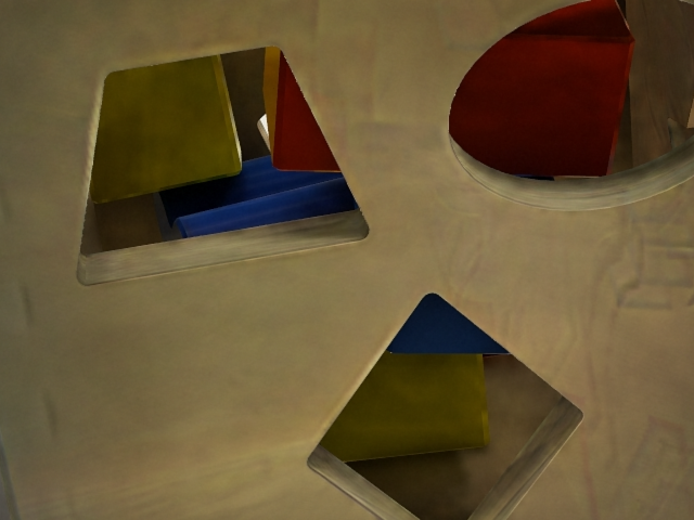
[request] I need to know which of the surface at column 120, row 78 and the surface at column 112, row 262 is farther from the camera.
[reply] The surface at column 120, row 78
[request] Depth to the surface at column 203, row 168, please. A rough figure will do.
[reply] 39 centimetres
[request] From where the camera stands, is the surface at column 656, row 51 or the surface at column 168, row 466 closer?
[reply] The surface at column 168, row 466
[request] Distance between the surface at column 168, row 466 and the surface at column 656, row 51 please
A rough figure will do.
[reply] 15 centimetres
[request] What's the z-distance of the surface at column 371, row 289 from the camera? A rough figure will do.
[reply] 30 centimetres
[request] how far between the surface at column 371, row 289 and the surface at column 203, row 168
A rough figure will do.
[reply] 10 centimetres
[request] Guess how far the surface at column 501, row 322 is from the lens. A rough figure will do.
[reply] 30 centimetres
